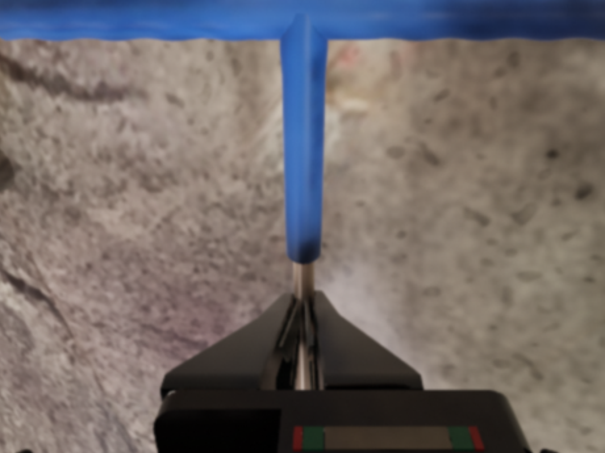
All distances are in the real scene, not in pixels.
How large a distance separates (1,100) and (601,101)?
300 mm

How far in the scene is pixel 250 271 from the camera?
257mm

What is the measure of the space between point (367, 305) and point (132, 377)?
18.8 centimetres

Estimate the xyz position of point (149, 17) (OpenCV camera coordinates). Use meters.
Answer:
(-0.041, -0.055, 0.135)

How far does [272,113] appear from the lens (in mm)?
218

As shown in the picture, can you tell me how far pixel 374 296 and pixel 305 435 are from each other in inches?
5.74

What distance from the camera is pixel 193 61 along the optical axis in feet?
0.741

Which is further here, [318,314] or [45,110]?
[45,110]

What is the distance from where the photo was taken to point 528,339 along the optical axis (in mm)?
205

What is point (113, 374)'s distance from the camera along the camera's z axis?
1.134 feet

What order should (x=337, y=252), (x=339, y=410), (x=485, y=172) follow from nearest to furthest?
(x=339, y=410) → (x=485, y=172) → (x=337, y=252)

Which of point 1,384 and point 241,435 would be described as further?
point 1,384

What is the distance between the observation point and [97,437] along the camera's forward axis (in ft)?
1.267

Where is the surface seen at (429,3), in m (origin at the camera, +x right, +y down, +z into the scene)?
(0.032, -0.057, 0.127)

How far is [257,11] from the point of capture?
13.2 centimetres

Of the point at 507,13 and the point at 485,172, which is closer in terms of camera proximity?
the point at 507,13

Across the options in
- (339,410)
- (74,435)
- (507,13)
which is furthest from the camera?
(74,435)

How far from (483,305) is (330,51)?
122mm

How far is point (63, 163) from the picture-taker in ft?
0.944

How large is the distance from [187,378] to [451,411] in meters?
0.053

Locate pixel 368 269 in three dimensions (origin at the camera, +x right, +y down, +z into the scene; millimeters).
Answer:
(30, 20, 226)

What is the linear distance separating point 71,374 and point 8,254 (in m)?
0.097

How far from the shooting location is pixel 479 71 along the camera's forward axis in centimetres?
17.6
